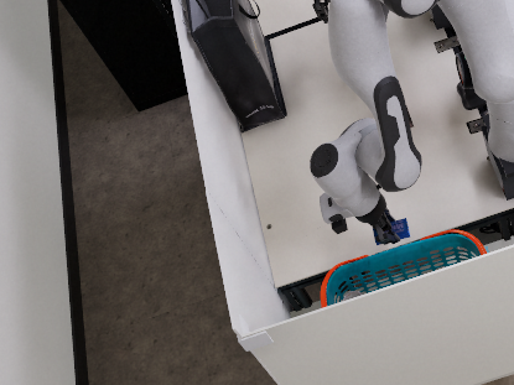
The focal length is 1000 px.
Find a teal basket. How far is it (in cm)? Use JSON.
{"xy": [359, 266], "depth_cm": 228.5}
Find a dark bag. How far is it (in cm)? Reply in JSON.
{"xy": [214, 11], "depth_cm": 269.9}
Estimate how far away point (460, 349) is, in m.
2.098
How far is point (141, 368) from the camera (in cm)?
328.0
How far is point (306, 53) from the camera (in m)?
2.759
